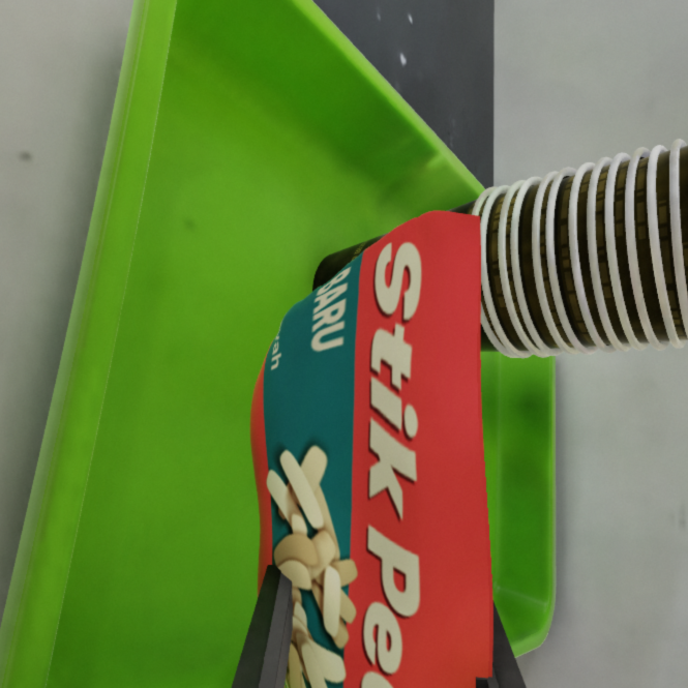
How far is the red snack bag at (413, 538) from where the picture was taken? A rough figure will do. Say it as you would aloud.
Eleven centimetres.
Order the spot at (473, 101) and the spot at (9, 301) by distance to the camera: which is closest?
The spot at (9, 301).
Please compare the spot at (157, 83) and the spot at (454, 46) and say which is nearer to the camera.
The spot at (157, 83).
